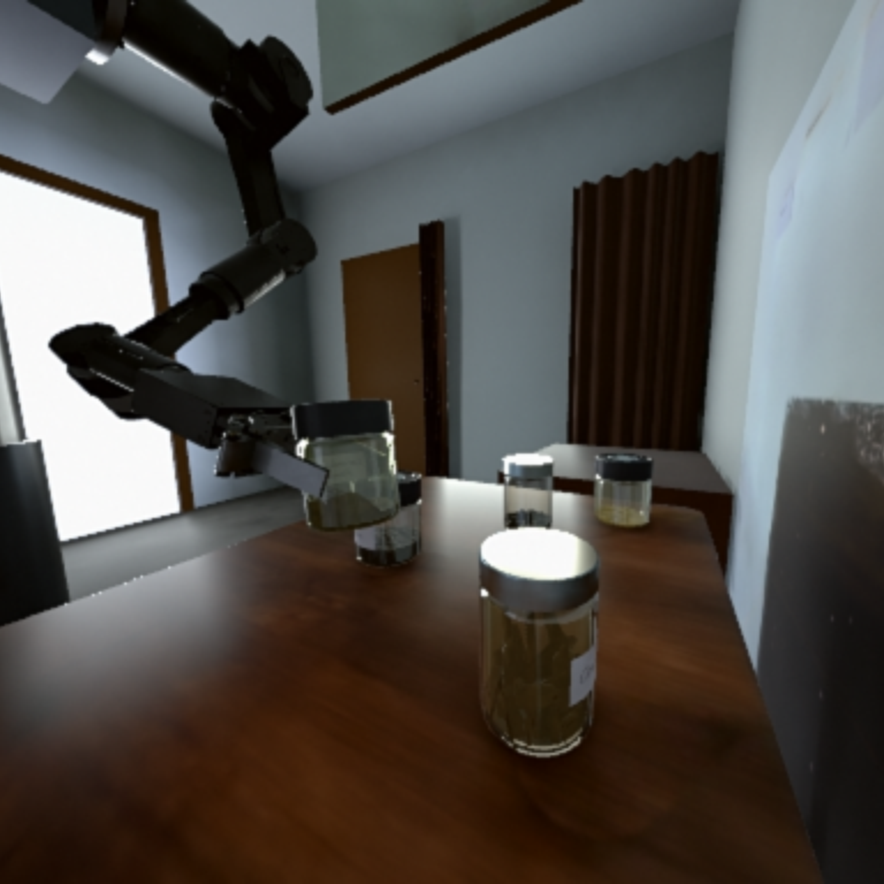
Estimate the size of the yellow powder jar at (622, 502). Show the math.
Real span: about 7.3 cm
Endpoints: (621, 526), (623, 481)
Span in pixels = sqrt((623 - 621)^2 + (526 - 481)^2) = 45 px
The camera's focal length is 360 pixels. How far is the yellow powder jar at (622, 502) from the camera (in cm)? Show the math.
Distance from the camera = focal length * real span / span in pixels = 360 * 7.3 / 45 = 58.4 cm
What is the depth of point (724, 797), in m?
0.189
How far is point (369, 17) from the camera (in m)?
0.520
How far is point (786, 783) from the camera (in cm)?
19.6
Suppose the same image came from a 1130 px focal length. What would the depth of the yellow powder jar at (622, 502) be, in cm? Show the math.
Distance from the camera = focal length * real span / span in pixels = 1130 * 7.3 / 45 = 183.3 cm
